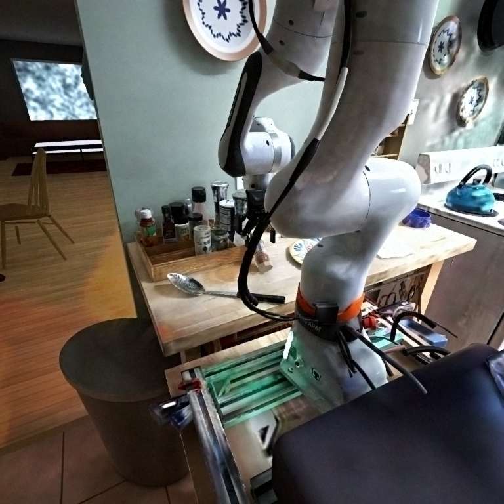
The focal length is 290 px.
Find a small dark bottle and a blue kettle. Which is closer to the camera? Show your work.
Small dark bottle: pixel (169, 234), depth ≈ 93.0 cm
Blue kettle: pixel (485, 199), depth ≈ 132.7 cm
Comparison: 93.0 < 132.7
Closer: small dark bottle
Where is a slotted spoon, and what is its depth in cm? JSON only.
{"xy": [170, 277], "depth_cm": 77.0}
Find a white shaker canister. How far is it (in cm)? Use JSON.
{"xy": [200, 246], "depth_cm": 86.1}
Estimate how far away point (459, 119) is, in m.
1.603
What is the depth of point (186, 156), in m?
1.004
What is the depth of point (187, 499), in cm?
112.7
